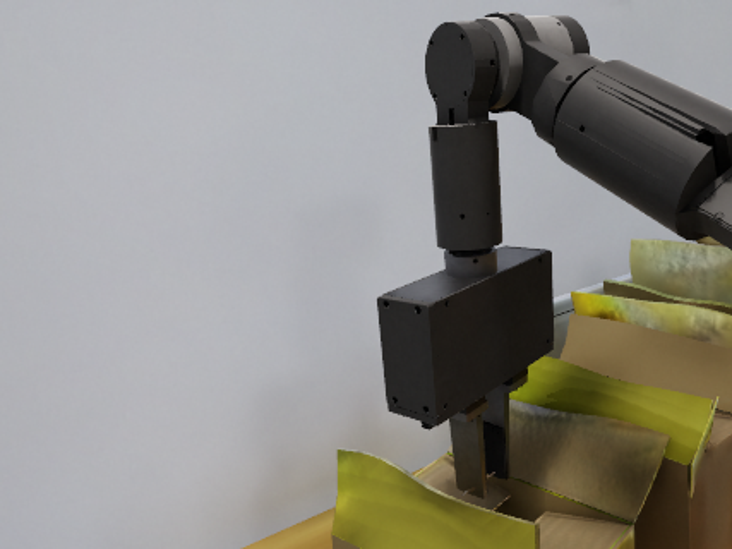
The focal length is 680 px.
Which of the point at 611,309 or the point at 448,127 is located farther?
the point at 611,309

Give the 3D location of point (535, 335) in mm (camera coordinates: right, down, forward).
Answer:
(131, 47, 525)

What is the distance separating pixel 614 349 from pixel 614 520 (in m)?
0.213

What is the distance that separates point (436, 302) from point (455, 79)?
147mm

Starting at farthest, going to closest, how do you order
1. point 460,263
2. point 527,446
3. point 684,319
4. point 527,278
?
point 684,319, point 527,446, point 527,278, point 460,263

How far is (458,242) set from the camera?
46.4 centimetres

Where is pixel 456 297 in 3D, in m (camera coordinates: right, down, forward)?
(0.059, 0.015, 0.443)

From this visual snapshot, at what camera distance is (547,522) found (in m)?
0.561

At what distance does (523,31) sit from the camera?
0.441 metres

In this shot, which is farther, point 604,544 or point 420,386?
point 604,544

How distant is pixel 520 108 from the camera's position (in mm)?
454

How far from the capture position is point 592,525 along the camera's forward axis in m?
0.538

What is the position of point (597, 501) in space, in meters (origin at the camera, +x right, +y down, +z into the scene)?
(0.187, 0.183, 0.548)

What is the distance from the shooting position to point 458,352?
1.480 feet

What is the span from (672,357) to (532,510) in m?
0.208

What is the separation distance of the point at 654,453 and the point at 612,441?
35 millimetres

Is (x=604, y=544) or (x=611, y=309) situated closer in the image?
(x=604, y=544)

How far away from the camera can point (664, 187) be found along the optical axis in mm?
336

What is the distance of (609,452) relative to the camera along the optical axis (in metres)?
0.568

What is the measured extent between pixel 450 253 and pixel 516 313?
0.067 metres

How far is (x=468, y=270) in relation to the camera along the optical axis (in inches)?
18.57

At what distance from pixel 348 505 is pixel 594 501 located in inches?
7.79

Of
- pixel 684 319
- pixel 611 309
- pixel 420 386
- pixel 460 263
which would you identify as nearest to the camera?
pixel 420 386
